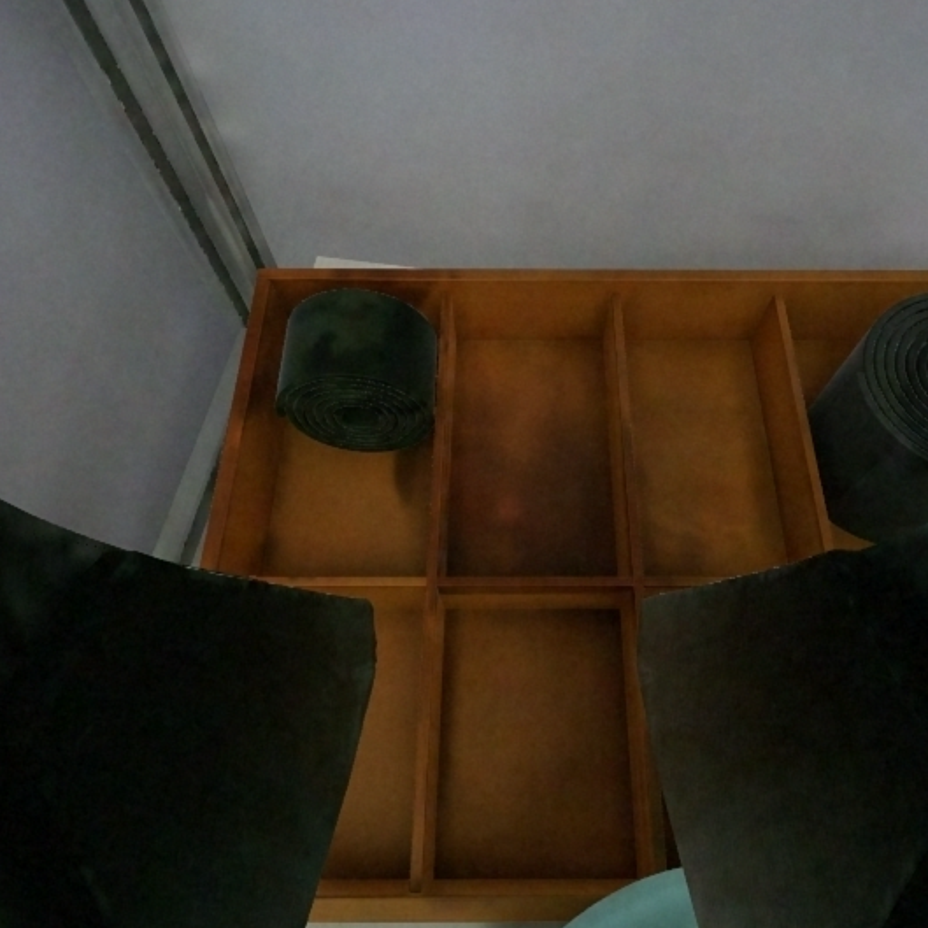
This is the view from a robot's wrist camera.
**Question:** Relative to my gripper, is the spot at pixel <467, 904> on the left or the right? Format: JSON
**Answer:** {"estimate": "left"}

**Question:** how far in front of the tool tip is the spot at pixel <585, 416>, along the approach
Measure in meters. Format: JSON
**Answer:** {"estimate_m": 0.218}

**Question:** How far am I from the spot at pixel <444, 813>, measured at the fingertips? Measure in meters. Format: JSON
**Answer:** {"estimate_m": 0.188}

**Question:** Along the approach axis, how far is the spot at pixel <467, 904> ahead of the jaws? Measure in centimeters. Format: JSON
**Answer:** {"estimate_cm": 3.3}

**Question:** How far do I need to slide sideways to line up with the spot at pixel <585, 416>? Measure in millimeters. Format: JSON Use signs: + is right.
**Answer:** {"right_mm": 35}

